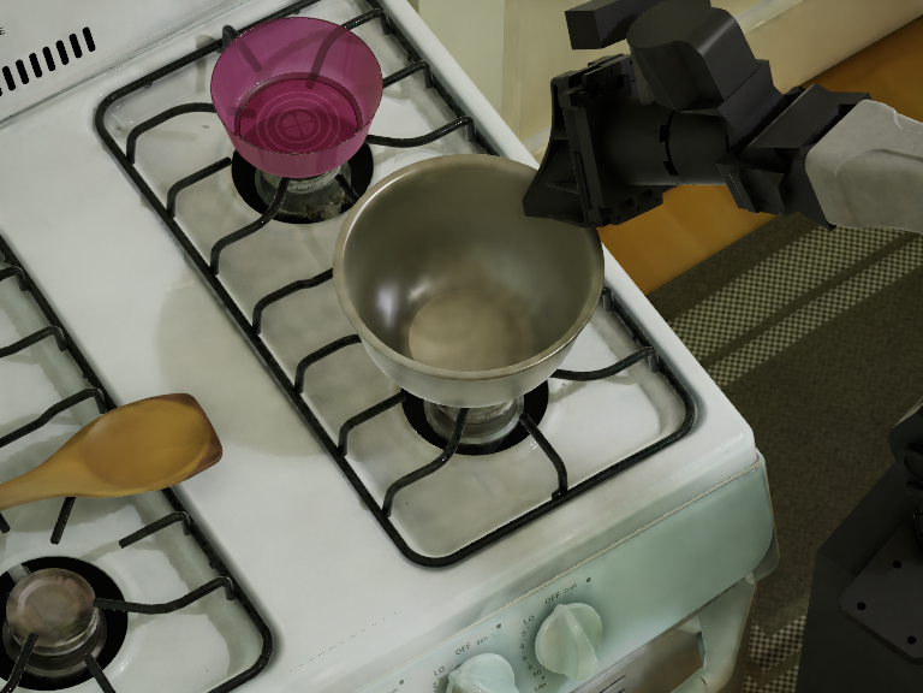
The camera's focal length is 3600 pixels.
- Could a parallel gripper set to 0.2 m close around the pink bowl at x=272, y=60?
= Yes
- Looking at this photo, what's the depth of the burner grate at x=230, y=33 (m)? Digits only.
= 2.59
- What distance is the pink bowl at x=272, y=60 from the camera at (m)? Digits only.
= 2.56
